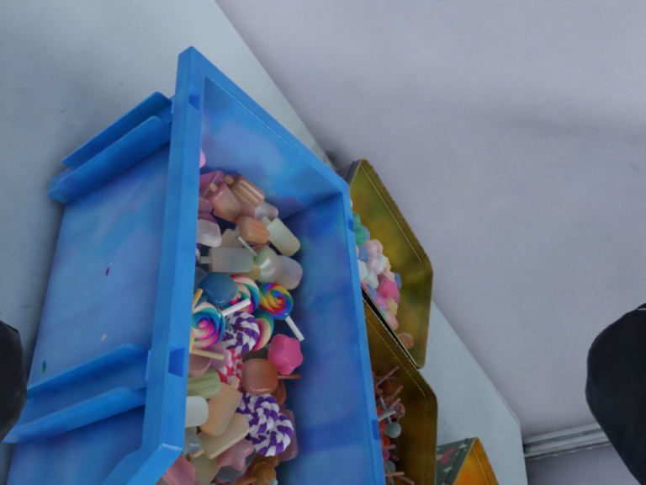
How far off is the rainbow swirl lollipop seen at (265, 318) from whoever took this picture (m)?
0.329 m or so.
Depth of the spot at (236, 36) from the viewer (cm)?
Around 59.2 cm.
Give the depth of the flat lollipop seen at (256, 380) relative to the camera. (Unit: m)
Maybe 0.311 m.
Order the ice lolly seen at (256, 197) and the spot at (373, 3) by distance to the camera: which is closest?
It's the ice lolly seen at (256, 197).
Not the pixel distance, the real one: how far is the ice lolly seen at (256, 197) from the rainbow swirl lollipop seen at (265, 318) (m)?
Just about 0.081 m.
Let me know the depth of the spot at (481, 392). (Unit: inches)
It's about 32.6 in away.
